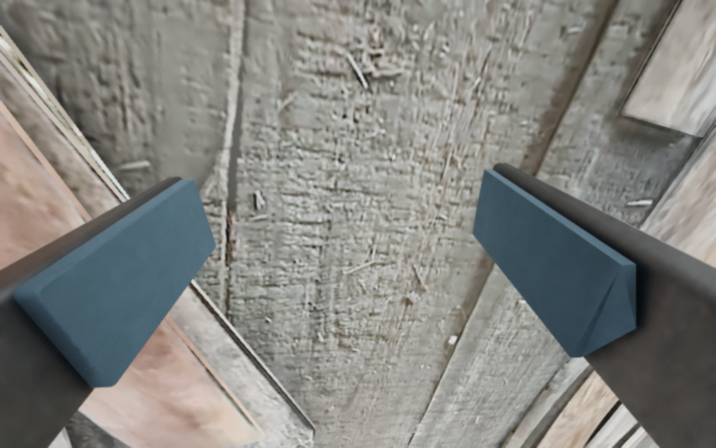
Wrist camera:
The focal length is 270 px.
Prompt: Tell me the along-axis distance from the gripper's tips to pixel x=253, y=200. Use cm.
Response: 8.0 centimetres

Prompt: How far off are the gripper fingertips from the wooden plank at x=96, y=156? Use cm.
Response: 12.6 centimetres

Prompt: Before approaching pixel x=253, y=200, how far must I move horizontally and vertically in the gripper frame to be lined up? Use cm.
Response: left 5.4 centimetres, down 3.2 centimetres

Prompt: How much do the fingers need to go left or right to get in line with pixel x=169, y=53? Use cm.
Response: left 7.7 centimetres

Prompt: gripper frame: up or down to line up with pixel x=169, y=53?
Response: up

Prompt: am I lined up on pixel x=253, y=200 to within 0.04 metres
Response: no

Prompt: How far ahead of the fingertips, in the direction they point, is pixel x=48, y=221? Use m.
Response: 0.030 metres

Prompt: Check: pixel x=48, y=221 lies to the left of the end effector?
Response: yes

